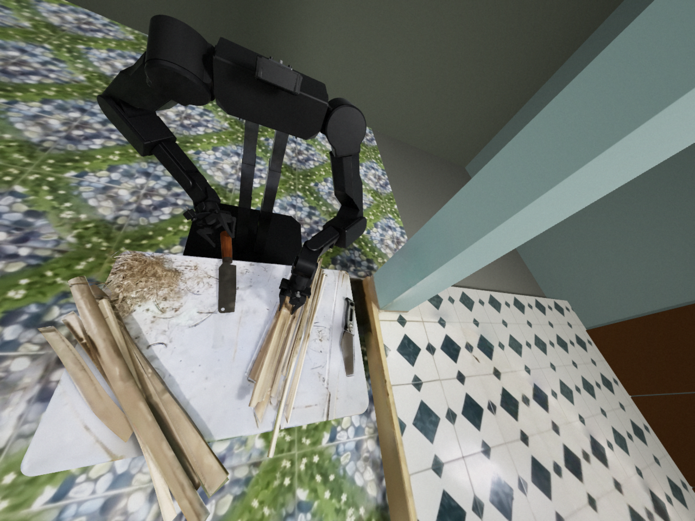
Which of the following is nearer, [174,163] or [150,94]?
[150,94]

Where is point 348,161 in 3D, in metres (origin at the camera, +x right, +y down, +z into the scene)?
(0.004, -0.313, 0.716)

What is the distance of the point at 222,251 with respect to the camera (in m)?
0.790

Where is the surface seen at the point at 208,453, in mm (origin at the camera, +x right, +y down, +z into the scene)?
(-322, 450, 524)

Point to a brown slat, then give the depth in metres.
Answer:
(133, 359), 0.546 metres

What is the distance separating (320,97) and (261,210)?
58.2 centimetres

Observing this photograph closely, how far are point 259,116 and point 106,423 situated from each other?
79.3 centimetres

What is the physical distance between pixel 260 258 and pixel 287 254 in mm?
160

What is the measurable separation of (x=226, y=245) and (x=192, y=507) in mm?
660

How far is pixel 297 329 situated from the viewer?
775 millimetres

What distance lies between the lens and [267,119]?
59.1cm

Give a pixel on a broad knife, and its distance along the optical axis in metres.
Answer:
(228,287), 0.752 metres

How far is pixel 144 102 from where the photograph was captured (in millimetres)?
597

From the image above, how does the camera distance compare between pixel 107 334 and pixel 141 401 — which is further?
pixel 107 334

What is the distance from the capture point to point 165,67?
1.500ft

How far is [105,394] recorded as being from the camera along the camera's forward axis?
515mm

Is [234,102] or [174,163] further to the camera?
[174,163]

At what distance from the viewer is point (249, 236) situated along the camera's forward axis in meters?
1.331

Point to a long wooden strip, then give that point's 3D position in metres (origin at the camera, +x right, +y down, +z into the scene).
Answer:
(283,317), at (-0.212, 0.189, 0.750)

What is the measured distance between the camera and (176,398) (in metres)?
0.562
